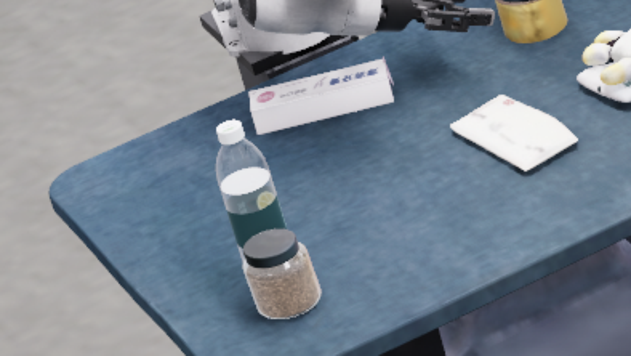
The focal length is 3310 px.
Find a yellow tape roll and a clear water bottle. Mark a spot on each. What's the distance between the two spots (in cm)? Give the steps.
Yellow tape roll: pixel (542, 20), depth ~ 442.6 cm
Clear water bottle: pixel (255, 188), depth ~ 395.9 cm
Offset across the image ~ 40.3 cm
Depth offset = 442.6 - 395.9 = 46.7 cm
Total distance = sqrt(offset across the image**2 + depth offset**2) = sqrt(40.3**2 + 46.7**2) = 61.7 cm
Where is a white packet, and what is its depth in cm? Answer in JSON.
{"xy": [513, 125], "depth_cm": 421.6}
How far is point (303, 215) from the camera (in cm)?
416.5
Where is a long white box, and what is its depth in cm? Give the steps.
Position in the image: (362, 93)
Edges: (251, 113), (391, 79)
Span in the image = sqrt((391 - 251)**2 + (113 - 79)**2) = 144 px
Physical span ~ 19.1 cm
Depth = focal length * physical span / span in the image = 3310 * 19.1 / 144 = 439.0 cm
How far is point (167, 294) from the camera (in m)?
4.068
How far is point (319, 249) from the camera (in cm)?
408.2
